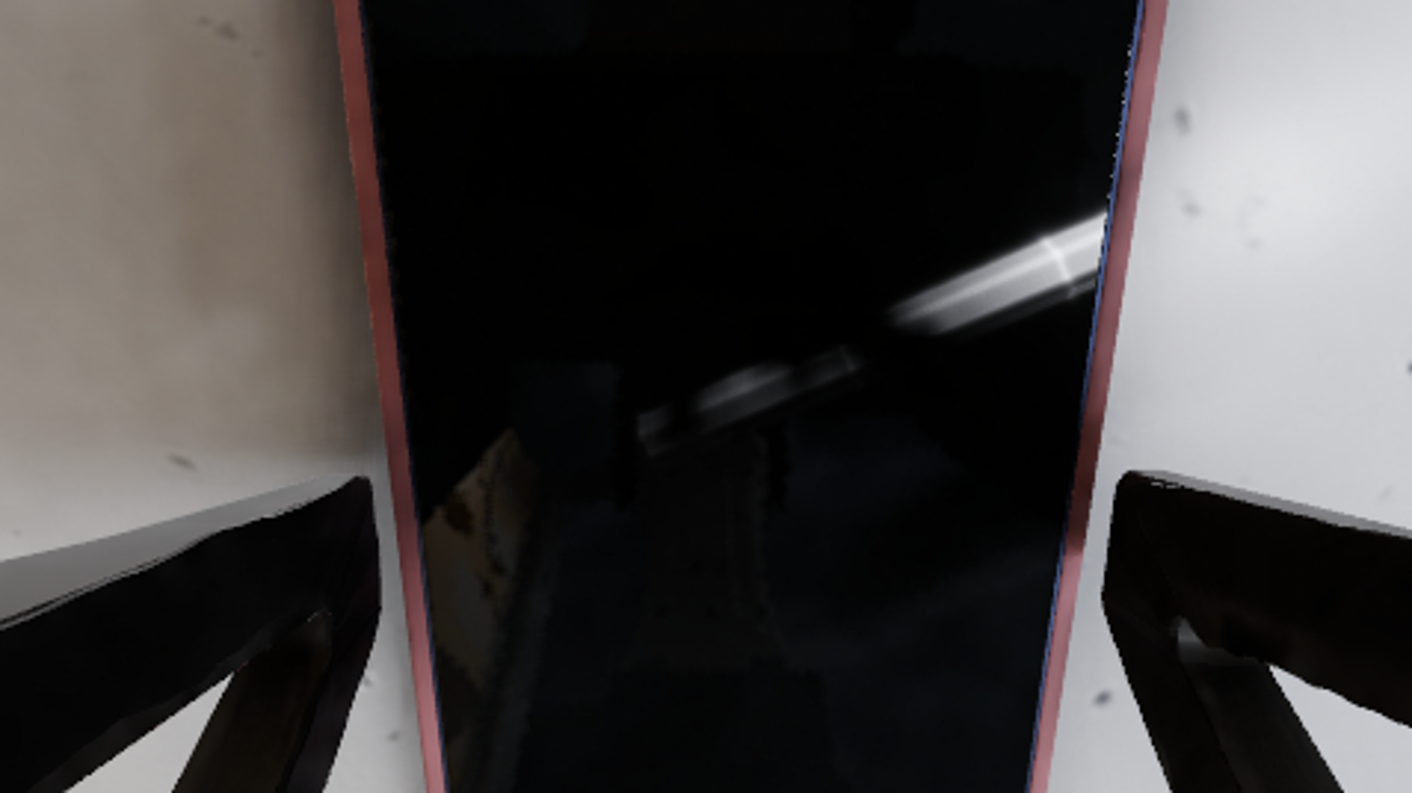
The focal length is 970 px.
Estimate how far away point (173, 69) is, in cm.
10.0
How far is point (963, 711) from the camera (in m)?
0.112
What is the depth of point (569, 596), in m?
0.107
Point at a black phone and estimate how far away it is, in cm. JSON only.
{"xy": [803, 747], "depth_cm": 11.4}
